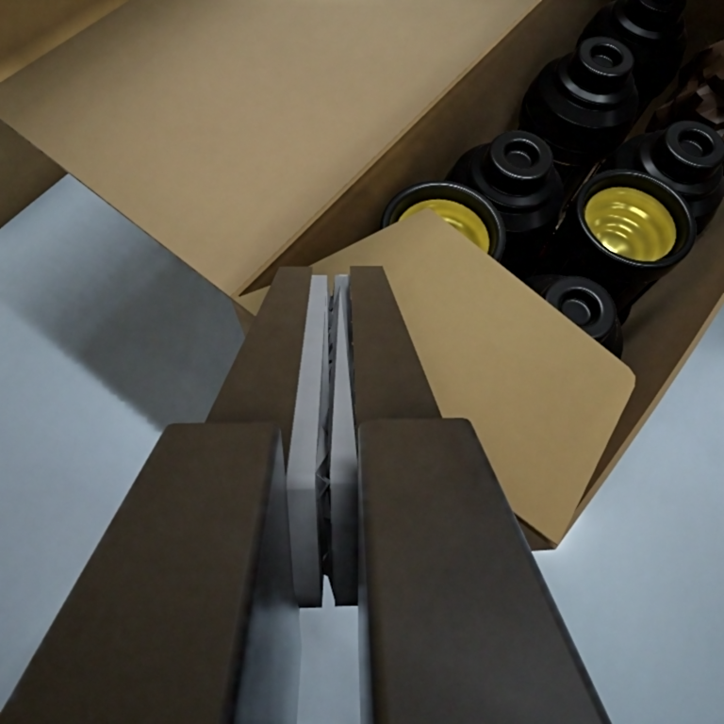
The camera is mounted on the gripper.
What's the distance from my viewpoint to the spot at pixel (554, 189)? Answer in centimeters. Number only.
15.6
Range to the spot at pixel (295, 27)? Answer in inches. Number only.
5.4
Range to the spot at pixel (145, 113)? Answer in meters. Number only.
0.122
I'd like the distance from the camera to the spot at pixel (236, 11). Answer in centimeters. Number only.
13.7
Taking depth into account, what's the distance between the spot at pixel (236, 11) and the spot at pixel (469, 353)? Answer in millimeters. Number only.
112
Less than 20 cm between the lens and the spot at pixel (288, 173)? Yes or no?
yes
